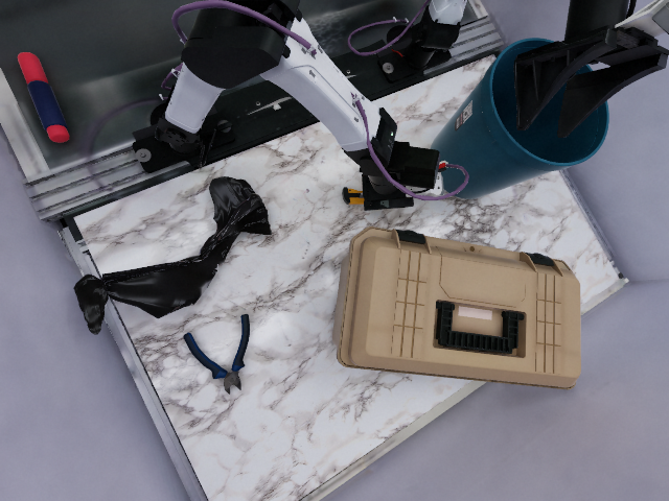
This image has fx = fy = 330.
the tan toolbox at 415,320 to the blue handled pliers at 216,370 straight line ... 15.5 inches
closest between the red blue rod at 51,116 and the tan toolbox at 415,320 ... the tan toolbox
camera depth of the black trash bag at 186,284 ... 24.6 inches
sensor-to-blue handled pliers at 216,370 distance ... 25.3 inches
